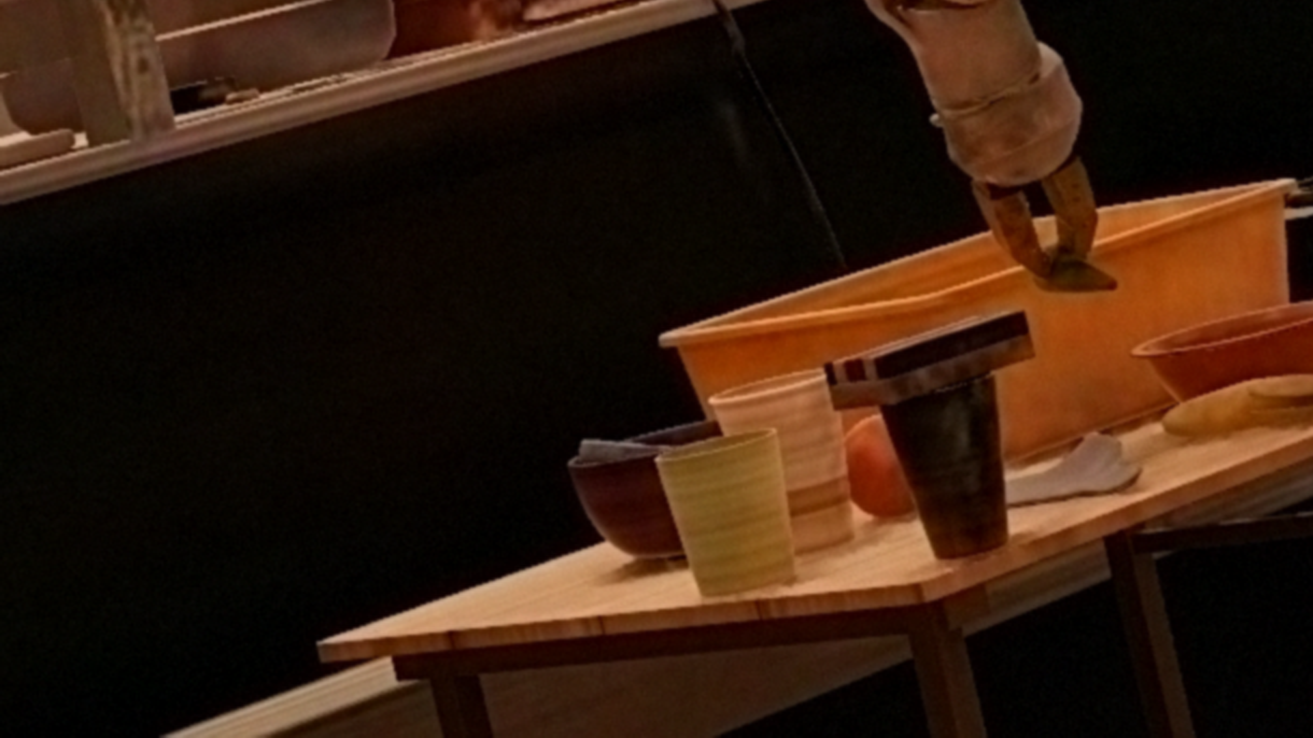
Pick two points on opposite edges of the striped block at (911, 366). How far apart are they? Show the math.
Actual size ≈ 13.8 cm
Edges: (828, 393), (1028, 329)
Size in pixels = √((1028 − 828)² + (393 − 329)²) = 210 px
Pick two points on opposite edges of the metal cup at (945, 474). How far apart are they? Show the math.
Actual size ≈ 6.1 cm
Edges: (908, 486), (1002, 457)
Size in pixels = √((1002 − 908)² + (486 − 457)²) = 98 px
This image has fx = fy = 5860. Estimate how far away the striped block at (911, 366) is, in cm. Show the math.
Distance from the camera = focal length × actual size / size in pixels = 5860 × 13.8 / 210 = 385.1 cm
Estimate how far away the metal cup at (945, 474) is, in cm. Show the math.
Distance from the camera = focal length × actual size / size in pixels = 5860 × 6.1 / 98 = 364.8 cm
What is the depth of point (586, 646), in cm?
387.7
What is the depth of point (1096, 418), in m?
4.150
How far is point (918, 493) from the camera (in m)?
3.648
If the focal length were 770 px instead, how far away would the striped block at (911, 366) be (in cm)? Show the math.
Distance from the camera = focal length × actual size / size in pixels = 770 × 13.8 / 210 = 50.6 cm
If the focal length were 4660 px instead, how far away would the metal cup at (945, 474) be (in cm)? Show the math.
Distance from the camera = focal length × actual size / size in pixels = 4660 × 6.1 / 98 = 290.1 cm
